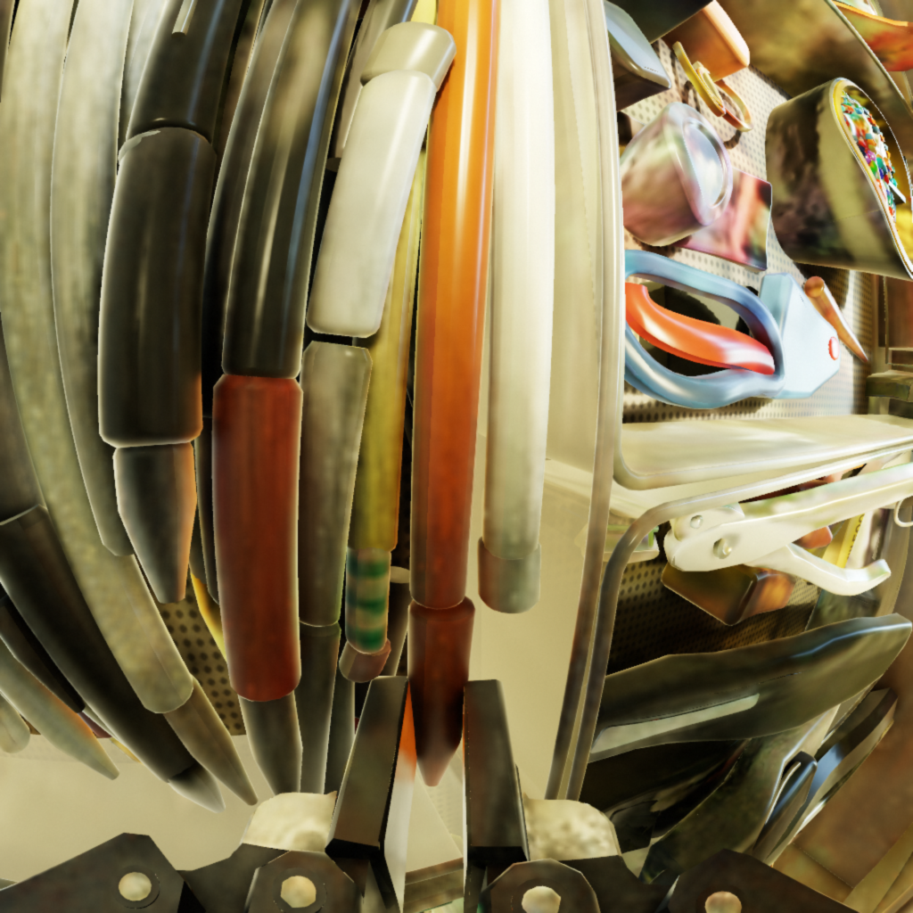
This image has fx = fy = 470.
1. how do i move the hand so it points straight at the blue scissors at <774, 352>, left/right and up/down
right by 3.2in, up by 2.7in
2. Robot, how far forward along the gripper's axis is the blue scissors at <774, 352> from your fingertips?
1.2in
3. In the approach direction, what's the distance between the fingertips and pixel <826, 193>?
2.2in
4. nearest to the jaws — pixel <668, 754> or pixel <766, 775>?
pixel <668, 754>
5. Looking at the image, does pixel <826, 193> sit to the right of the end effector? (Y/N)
Y
